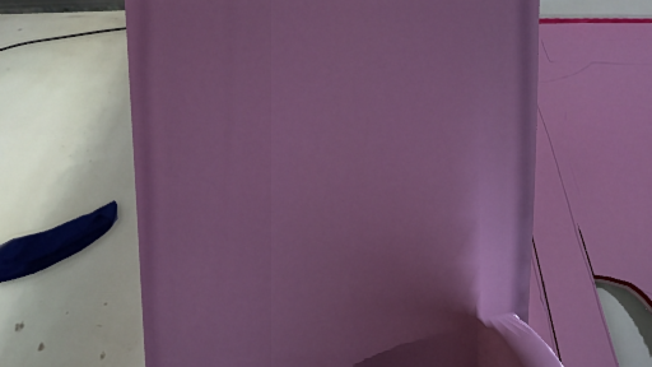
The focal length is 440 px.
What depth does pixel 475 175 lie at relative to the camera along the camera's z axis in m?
0.068

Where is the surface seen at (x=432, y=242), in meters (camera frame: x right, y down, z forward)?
(0.016, 0.009, 0.067)

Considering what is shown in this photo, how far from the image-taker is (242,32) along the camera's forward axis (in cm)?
7.1

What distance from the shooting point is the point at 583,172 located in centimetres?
76.7

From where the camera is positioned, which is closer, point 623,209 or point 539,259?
point 539,259

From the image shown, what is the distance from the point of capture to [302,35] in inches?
2.77

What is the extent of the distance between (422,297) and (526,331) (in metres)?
0.015

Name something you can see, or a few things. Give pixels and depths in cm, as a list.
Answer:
- navy blue cloth (36, 258): 76.5 cm

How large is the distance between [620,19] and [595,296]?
838 mm

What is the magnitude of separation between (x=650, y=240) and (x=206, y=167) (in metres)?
0.796

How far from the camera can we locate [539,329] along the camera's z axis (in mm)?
589

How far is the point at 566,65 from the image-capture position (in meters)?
0.976

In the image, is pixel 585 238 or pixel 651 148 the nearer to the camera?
pixel 585 238

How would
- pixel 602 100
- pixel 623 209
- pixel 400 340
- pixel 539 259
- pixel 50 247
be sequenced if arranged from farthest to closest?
1. pixel 602 100
2. pixel 50 247
3. pixel 623 209
4. pixel 539 259
5. pixel 400 340

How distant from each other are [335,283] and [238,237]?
1.7 cm

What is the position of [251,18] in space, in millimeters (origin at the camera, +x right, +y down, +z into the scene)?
(-12, -27, 71)

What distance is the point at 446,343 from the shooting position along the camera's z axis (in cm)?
6.4

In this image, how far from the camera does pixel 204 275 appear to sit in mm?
70
